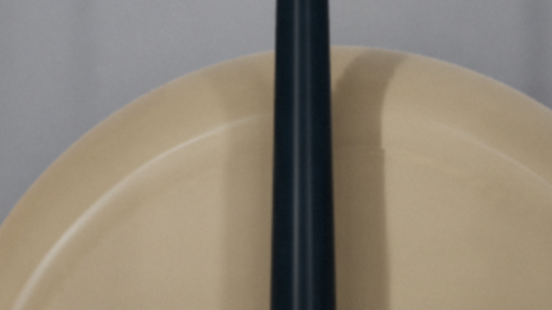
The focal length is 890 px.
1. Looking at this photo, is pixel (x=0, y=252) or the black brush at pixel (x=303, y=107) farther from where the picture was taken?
pixel (x=0, y=252)
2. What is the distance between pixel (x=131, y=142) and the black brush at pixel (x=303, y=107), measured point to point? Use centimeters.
approximately 2.8 centimeters
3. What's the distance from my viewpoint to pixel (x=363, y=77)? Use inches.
approximately 4.1 inches
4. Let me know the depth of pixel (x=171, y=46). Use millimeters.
approximately 203 millimeters
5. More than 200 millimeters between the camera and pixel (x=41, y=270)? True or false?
false
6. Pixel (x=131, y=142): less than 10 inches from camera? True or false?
true
